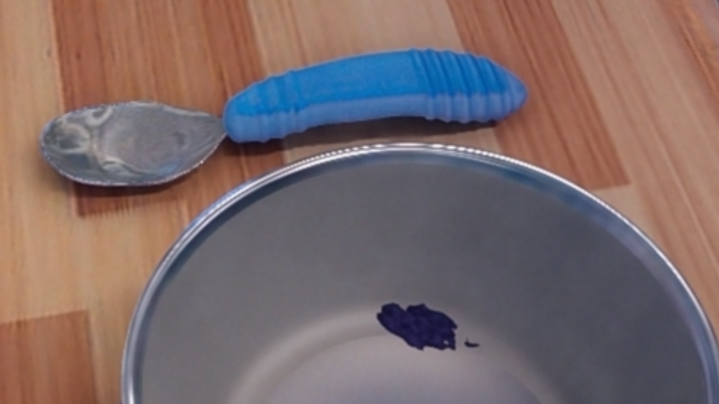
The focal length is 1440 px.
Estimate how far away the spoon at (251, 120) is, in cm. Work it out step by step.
Physical span ≈ 12.9 cm
Opposite edges: (46, 159), (509, 72)
Span in pixels = sqrt((509 - 46)^2 + (159 - 72)^2) = 471 px
Distance = focal length * physical span / span in pixels = 1440 * 12.9 / 471 = 39.4 cm
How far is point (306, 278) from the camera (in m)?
0.338
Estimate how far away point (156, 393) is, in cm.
30.1
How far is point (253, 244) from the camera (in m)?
0.323
